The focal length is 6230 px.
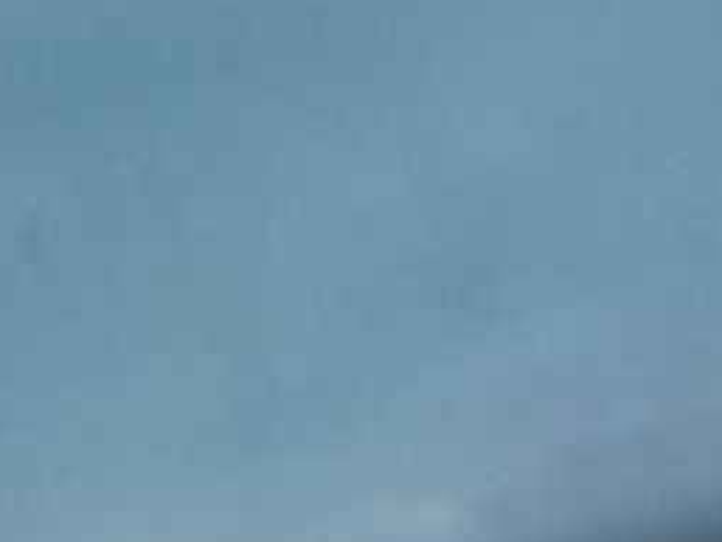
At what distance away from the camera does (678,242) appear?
3.682 m

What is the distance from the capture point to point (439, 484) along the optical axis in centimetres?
375.1

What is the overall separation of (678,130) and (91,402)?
38.3 centimetres

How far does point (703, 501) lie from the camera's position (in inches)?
149.00

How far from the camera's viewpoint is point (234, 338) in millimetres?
3674

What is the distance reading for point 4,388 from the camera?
3.671 m

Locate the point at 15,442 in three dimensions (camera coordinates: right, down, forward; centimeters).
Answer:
(-20.5, 10.2, 369.2)

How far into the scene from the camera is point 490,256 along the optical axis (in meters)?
3.669

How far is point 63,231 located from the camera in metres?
3.618

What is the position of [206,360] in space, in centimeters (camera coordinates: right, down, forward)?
(-9.1, 5.3, 368.0)

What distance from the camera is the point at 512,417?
3.732 meters

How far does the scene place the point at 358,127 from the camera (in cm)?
360.8

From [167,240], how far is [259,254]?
2.21 inches

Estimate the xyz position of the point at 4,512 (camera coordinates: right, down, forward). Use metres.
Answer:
(-0.213, 0.144, 3.718)
